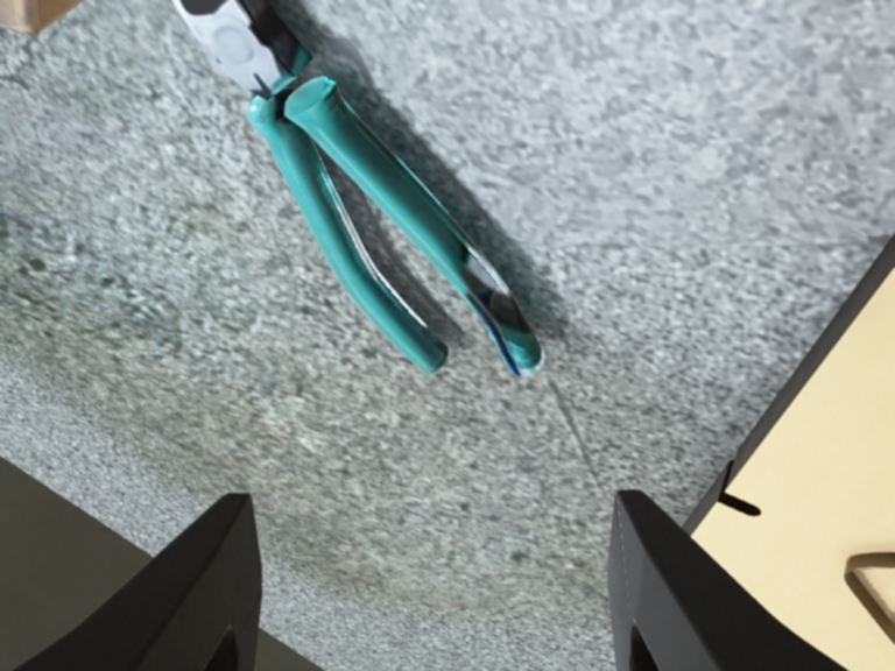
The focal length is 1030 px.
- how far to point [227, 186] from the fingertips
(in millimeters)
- 257 mm
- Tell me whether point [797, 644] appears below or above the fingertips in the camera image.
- below
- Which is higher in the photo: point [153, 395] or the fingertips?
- point [153, 395]
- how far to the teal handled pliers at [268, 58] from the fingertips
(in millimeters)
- 194 mm
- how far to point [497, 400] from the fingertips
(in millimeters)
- 263 mm
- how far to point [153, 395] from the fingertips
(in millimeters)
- 406 mm
